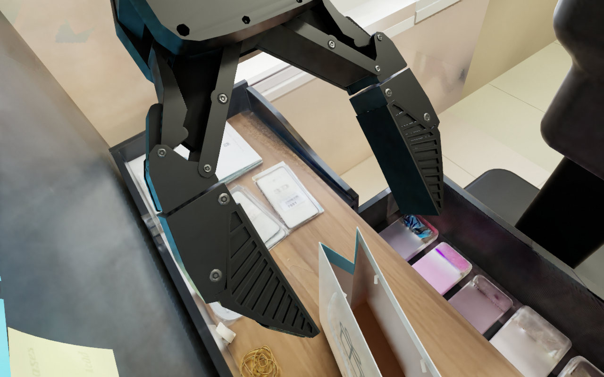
farther object (the spot at (176, 41) | the screen protector packet at (275, 187)) = The screen protector packet at (275, 187).
the spot at (374, 117) depth value = 0.18 meters.
depth at the spot at (587, 289) = 0.52 meters.
camera depth of the spot at (228, 290) = 0.13 meters.
